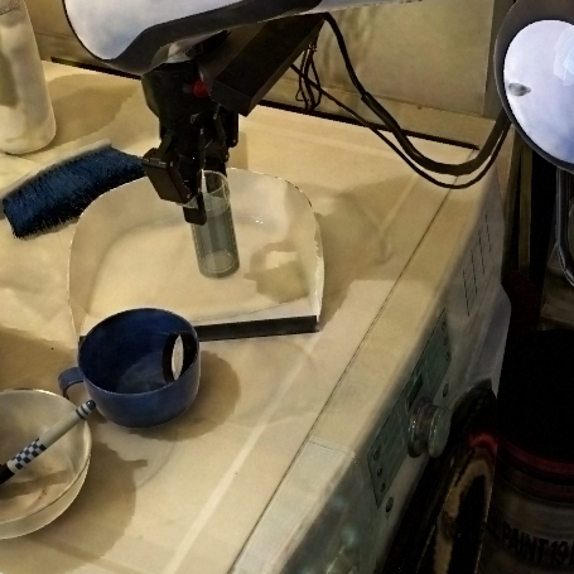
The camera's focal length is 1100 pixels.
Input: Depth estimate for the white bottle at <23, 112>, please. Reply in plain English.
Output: I'd estimate 1.241 meters.
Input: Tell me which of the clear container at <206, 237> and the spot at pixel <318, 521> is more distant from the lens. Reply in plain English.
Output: The clear container at <206, 237> is further.
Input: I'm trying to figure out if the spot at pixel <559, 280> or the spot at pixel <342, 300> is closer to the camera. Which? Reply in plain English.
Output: Pretty sure it's the spot at pixel <342, 300>.
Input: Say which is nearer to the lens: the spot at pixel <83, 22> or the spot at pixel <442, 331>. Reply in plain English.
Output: The spot at pixel <83, 22>.
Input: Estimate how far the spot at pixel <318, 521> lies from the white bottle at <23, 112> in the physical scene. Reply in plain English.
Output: Roughly 0.620 meters.
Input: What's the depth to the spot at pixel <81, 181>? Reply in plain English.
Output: Looks like 1.180 meters.
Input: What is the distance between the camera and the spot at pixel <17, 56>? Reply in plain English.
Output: Its depth is about 1.197 meters.
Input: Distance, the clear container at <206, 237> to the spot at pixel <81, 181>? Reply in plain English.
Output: Estimated: 0.203 meters.
